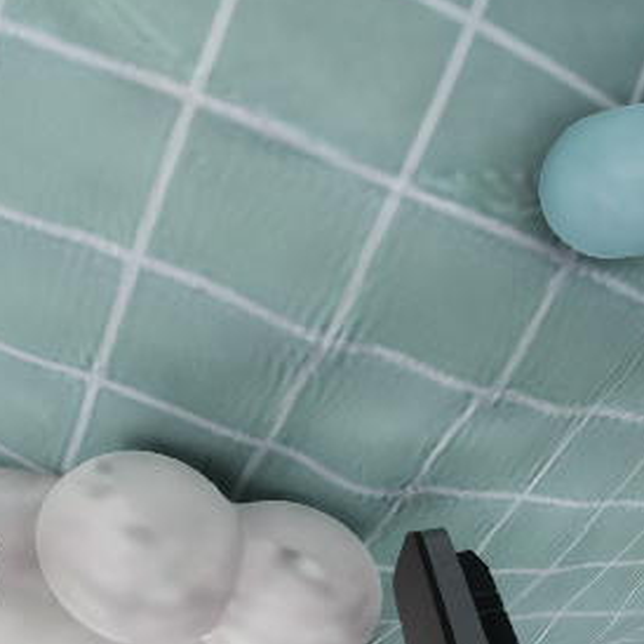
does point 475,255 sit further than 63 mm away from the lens Yes.
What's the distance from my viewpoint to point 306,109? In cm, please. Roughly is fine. 10
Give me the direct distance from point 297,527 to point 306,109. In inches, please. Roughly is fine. 4
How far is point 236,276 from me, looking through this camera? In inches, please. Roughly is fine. 4
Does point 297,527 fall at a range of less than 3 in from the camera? No.
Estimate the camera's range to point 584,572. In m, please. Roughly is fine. 0.21
